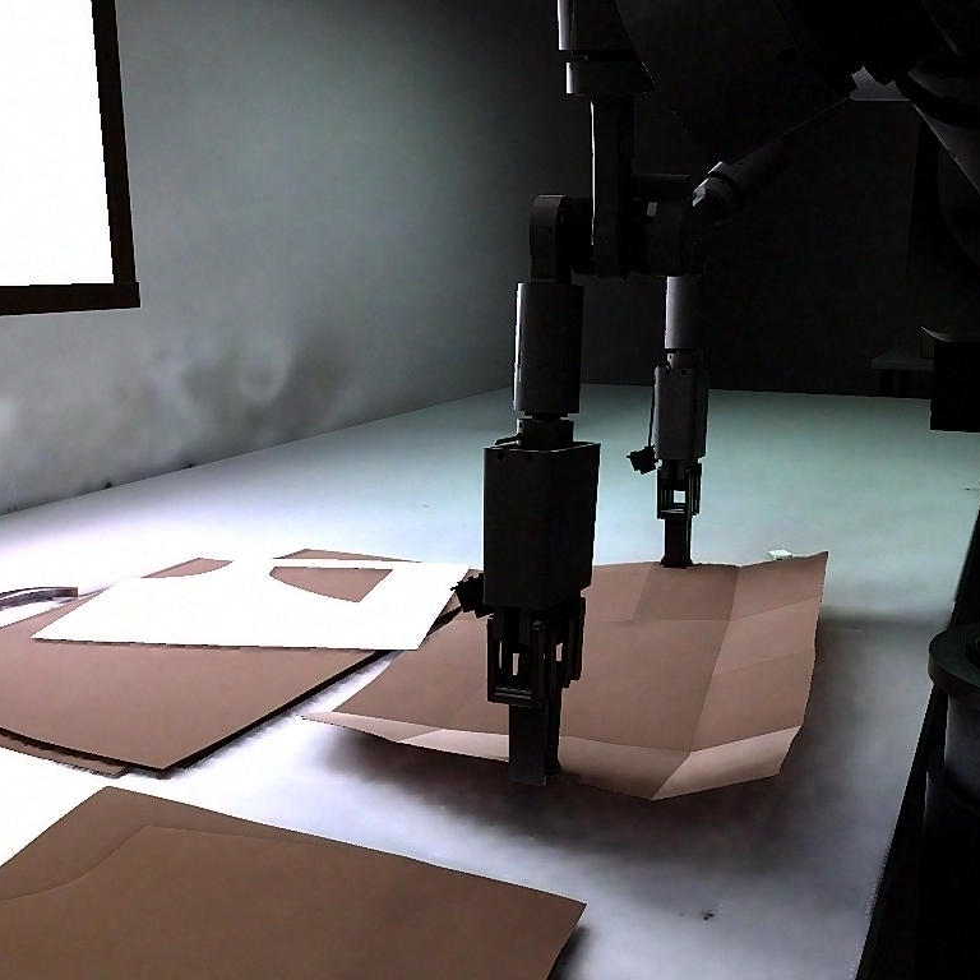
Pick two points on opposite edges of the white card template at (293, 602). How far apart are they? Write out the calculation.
True size ≈ 37.1 cm
Opposite edges: (92, 598), (443, 606)
Size in the image = √((443 - 92)² + (606 - 598)²) = 351 px
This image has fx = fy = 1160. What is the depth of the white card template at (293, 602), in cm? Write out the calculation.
Distance = focal length × true size / size in the image = 1160 × 37.1 / 351 = 122.6 cm
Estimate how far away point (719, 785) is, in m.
0.689
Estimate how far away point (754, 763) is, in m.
0.718
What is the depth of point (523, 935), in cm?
60.6
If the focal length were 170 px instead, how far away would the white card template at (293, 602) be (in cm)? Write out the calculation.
Distance = focal length × true size / size in the image = 170 × 37.1 / 351 = 18.0 cm
